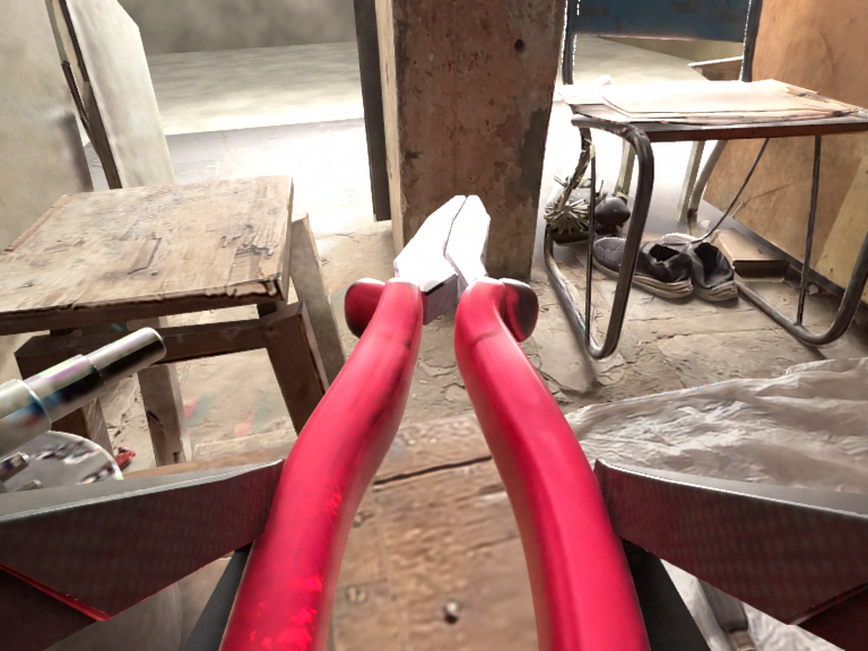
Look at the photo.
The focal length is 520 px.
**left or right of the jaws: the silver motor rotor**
left

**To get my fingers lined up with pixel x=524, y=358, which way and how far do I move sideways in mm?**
right 17

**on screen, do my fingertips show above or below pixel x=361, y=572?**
above

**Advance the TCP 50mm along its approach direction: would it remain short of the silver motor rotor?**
yep

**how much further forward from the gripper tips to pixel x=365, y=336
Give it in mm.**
30

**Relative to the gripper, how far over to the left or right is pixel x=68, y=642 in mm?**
left 89

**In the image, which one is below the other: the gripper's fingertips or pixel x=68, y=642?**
pixel x=68, y=642

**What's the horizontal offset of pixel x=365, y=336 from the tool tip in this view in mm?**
left 15

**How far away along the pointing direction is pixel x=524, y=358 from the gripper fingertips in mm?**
22

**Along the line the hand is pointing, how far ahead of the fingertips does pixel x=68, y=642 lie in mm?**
31

